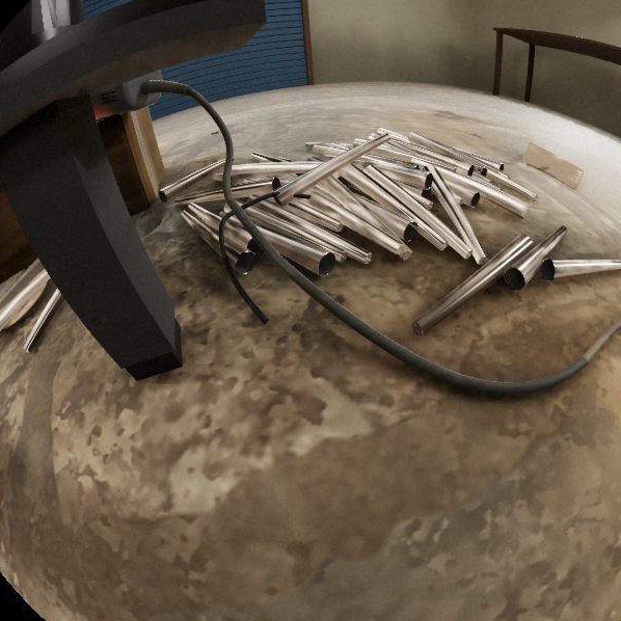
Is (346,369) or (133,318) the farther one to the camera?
(346,369)

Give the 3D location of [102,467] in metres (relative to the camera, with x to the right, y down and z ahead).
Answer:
(-0.132, 0.098, 0.137)

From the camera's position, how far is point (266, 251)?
0.695 ft

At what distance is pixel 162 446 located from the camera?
0.148 meters

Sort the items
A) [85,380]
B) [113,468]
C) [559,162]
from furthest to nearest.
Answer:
[559,162] > [85,380] > [113,468]

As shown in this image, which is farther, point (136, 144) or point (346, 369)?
point (136, 144)

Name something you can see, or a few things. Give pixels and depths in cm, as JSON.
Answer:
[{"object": "shiny tube", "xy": [8, 311], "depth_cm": 22.7}, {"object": "steel tube", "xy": [207, 170], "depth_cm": 42.4}, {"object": "grey cord", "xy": [279, 263], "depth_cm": 20.6}]

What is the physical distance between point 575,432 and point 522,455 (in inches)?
1.74

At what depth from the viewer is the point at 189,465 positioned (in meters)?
0.140

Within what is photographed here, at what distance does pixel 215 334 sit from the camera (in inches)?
7.95

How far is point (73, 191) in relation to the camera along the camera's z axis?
9.2 cm

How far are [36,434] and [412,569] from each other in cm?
26.7

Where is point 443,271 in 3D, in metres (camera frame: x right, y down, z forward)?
(0.108, -0.032, 0.224)

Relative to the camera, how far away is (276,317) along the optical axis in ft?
0.681

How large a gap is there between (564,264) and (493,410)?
161mm

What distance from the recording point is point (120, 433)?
0.503 feet

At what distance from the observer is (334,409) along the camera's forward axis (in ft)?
0.514

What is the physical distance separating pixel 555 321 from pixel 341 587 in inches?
8.94
